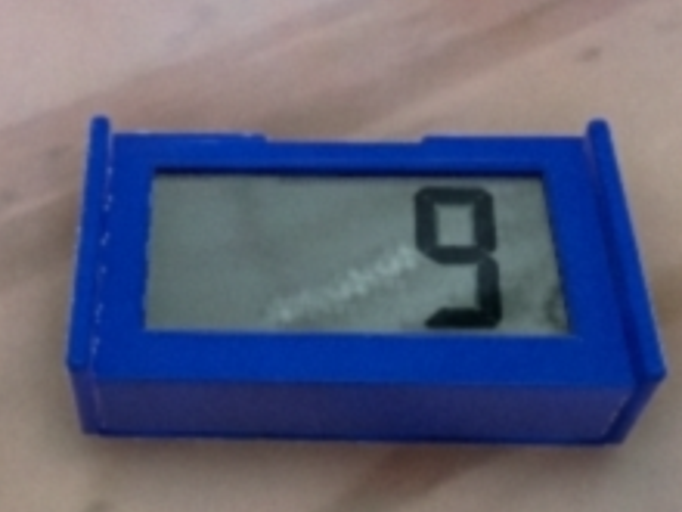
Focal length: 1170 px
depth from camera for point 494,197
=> 5.5 inches
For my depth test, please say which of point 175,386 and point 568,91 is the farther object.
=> point 568,91
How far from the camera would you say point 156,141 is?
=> 5.4 inches
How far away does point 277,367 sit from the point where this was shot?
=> 4.8 inches
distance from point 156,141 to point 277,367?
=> 1.3 inches
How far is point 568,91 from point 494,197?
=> 1.4 inches
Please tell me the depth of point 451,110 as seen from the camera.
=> 6.5 inches
